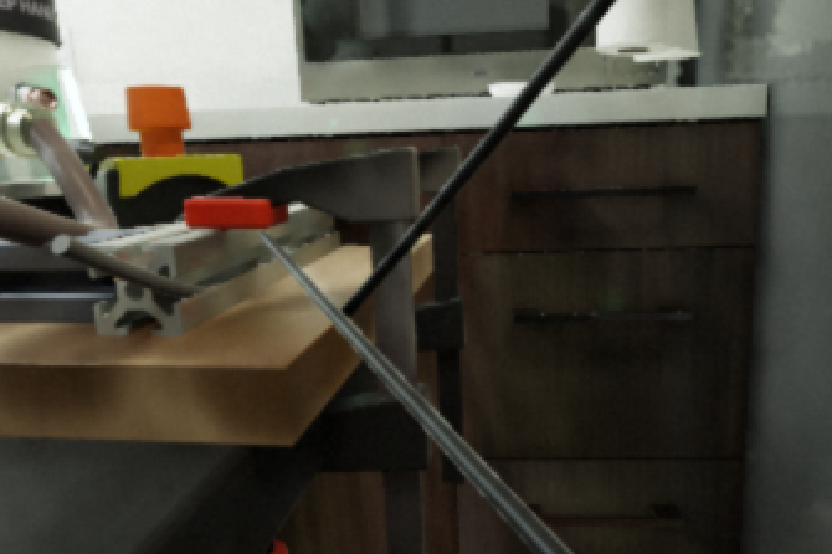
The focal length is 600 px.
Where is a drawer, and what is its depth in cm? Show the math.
Position in the image: (681, 195)
Endpoints: (607, 129), (611, 248)
Apparent size = sqrt((611 - 607)^2 + (248 - 129)^2) = 119 px
Real size ≈ 15.0 cm
Distance = focal length * real size / apparent size = 600 * 15.0 / 119 = 75.6 cm
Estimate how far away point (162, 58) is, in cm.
137.0
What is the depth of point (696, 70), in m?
0.987
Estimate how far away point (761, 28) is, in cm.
74.2
